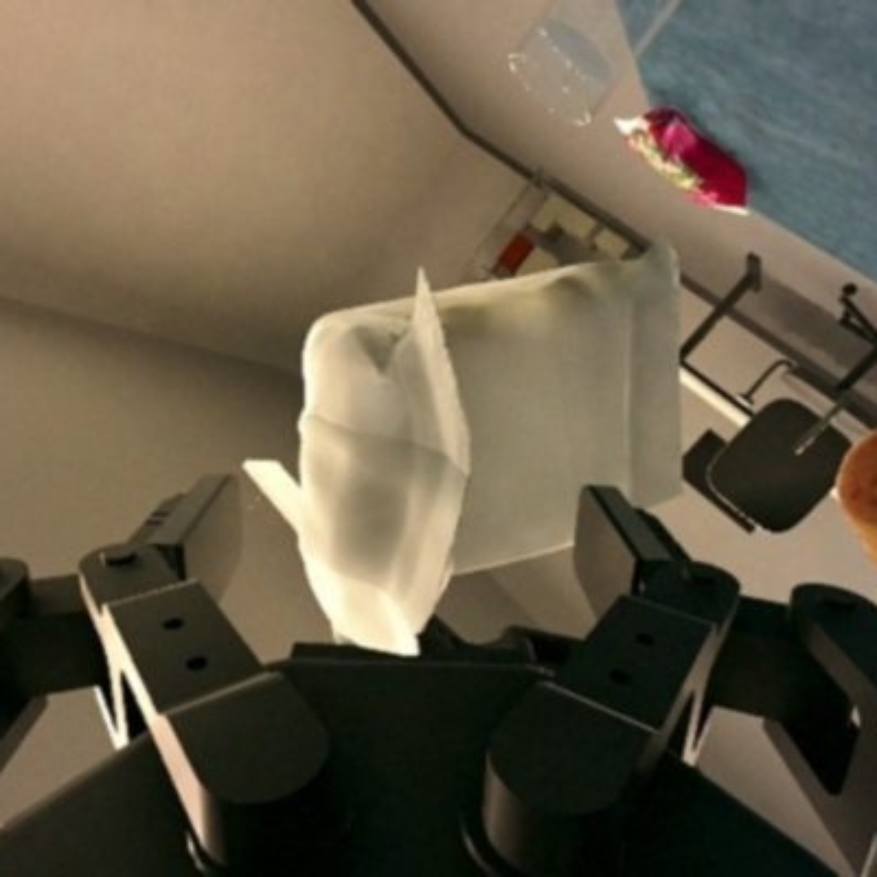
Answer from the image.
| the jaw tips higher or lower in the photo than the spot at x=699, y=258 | lower |
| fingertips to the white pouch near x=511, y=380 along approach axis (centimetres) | 6.5 |
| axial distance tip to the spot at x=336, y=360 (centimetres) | 2.8 |
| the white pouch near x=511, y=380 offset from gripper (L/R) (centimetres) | right by 3.3 |
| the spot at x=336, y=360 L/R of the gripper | left |
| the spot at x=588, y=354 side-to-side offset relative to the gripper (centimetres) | right by 5.7 |
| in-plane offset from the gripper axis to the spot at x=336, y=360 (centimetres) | left by 1.9, then up by 3.0 |
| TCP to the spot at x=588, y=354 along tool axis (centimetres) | 6.8 |
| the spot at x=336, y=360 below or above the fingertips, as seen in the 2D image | above |
